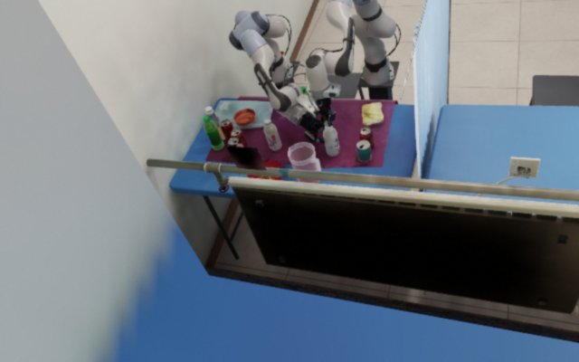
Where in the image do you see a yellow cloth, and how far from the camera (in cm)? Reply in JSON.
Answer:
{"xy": [373, 112], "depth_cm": 252.2}

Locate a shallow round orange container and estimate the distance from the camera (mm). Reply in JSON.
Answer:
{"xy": [242, 116], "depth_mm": 2745}

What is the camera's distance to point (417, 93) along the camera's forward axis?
1.967 meters

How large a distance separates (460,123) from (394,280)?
32.65 inches

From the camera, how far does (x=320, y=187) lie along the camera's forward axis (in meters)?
2.096

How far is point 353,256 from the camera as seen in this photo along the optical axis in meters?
2.384

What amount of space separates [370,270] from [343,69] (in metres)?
0.994

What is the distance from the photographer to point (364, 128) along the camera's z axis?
2348mm

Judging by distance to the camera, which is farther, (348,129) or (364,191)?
(348,129)

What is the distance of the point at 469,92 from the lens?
11.921 ft

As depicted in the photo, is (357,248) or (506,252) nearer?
(506,252)

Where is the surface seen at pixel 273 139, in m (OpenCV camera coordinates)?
(-0.080, -0.208, 2.482)

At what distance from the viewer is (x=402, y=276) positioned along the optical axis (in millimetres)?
2383

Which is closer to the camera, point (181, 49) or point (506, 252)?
point (506, 252)

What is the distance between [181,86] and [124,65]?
1.572 feet

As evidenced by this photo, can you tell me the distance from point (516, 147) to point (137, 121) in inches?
68.07

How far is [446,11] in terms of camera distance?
8.914 ft

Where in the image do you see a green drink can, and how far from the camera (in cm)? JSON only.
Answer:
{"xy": [365, 155], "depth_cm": 231.4}

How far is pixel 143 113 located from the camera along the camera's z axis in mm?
2326

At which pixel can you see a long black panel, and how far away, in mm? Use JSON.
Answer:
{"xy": [308, 224], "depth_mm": 2297}

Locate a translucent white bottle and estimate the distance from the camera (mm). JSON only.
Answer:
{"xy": [334, 144], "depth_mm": 2362}

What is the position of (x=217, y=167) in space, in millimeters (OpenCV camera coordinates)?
(-324, -59, 2213)
